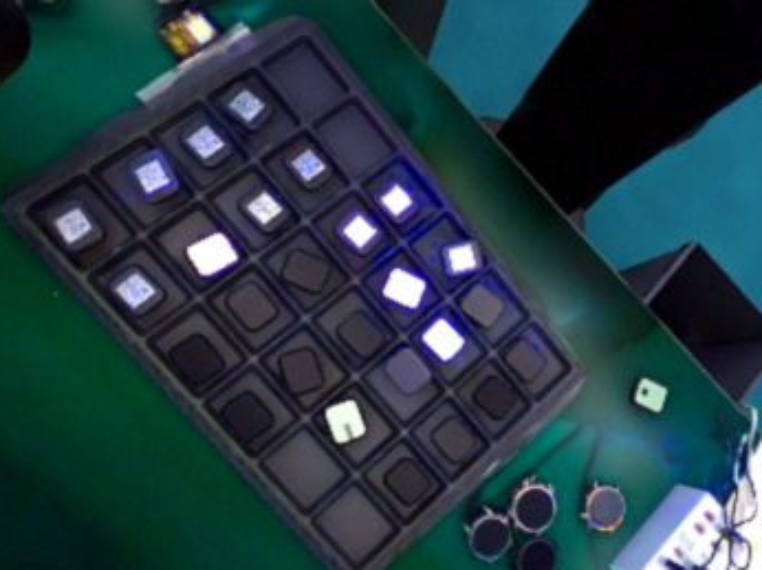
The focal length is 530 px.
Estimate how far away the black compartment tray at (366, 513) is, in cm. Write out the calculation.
True size: about 49.5 cm
Opposite edges: (143, 101), (480, 484)
Size in pixels = sqrt((480 - 143)^2 + (484 - 101)^2) = 510 px
Distance from the camera = focal length * true size / size in pixels = 530 * 49.5 / 510 = 51.4 cm
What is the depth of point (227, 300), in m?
0.498
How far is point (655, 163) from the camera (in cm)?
154.1
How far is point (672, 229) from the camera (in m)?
1.544
